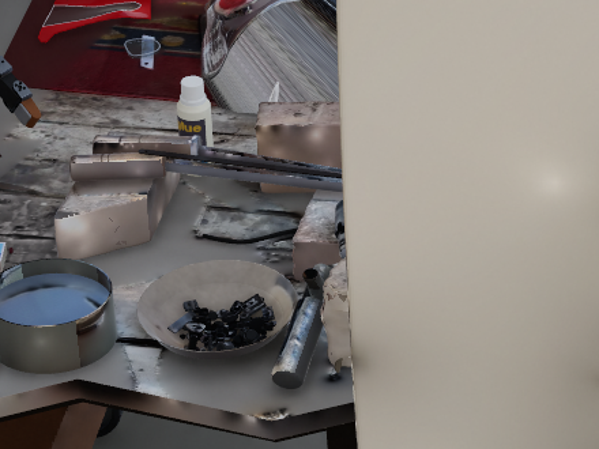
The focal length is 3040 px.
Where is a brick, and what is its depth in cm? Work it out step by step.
Position in the image: (117, 219)
Edges: (114, 179), (121, 248)
Size in the image = √((121 − 114)² + (248 − 179)²) = 69 px
Real size ≈ 9.4 cm
Depth = focal length × real size / size in the image = 3040 × 9.4 / 69 = 414.1 cm
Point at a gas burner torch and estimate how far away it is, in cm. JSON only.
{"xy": [302, 327], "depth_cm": 379.4}
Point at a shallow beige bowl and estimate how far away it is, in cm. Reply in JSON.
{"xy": [214, 275], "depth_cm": 395.3}
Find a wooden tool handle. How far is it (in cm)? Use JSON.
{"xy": [79, 163], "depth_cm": 405.8}
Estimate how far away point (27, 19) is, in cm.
461.6
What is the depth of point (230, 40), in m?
4.367
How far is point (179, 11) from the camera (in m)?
4.625
